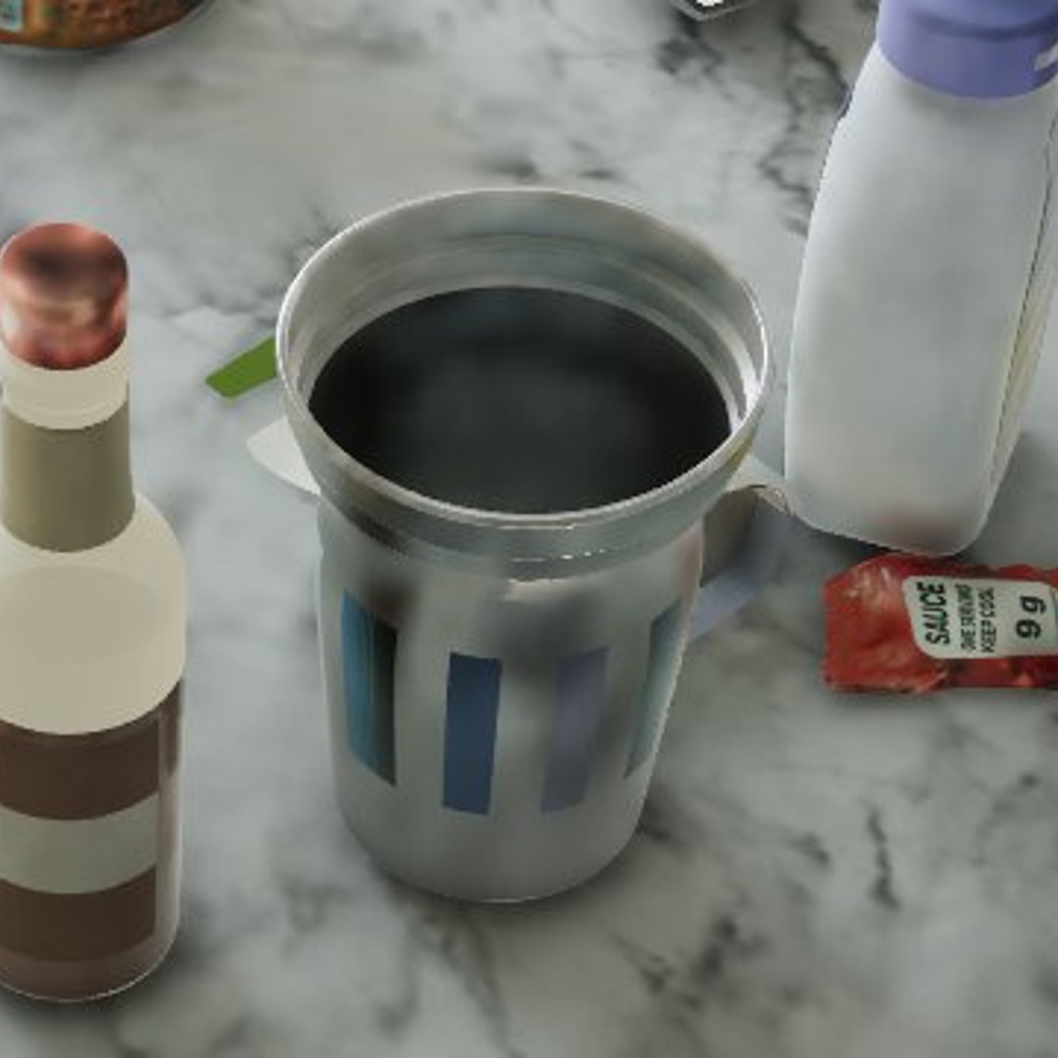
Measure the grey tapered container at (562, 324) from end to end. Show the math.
Real size: about 14.2 cm
Opposite edges: (369, 854), (576, 188)
Size in the image = sqrt((576 - 369)^2 + (854 - 188)^2) = 697 px
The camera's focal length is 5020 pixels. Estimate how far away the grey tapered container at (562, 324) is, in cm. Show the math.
Depth = focal length * real size / size in the image = 5020 * 14.2 / 697 = 102.3 cm
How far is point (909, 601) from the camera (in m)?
1.077
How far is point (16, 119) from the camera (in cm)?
119.7
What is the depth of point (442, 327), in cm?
100.2
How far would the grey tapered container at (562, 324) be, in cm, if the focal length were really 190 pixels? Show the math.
Depth = focal length * real size / size in the image = 190 * 14.2 / 697 = 3.9 cm
